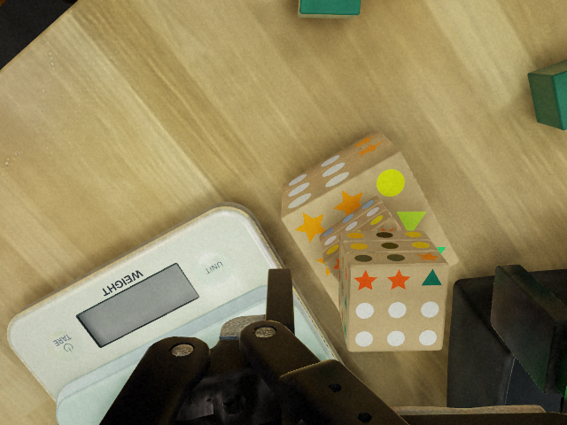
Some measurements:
the spot at pixel (x=48, y=210) distance to camera:
26.9 cm
the spot at pixel (x=275, y=72) range from camera:
24.6 cm
farthest of the spot at pixel (x=267, y=413) and the small cube located at (x=378, y=312):
The small cube located at (x=378, y=312)
lens-to-spot at pixel (x=468, y=327) distance:
25.5 cm
estimated depth of the spot at pixel (x=98, y=78):
24.8 cm
true distance the spot at pixel (x=267, y=413) to the small cube located at (x=378, y=312):
5.2 cm
straight-line distance the spot at pixel (x=383, y=121) to the spot at pixel (x=90, y=48):
14.6 cm
the spot at pixel (x=90, y=48) camera range:
24.4 cm
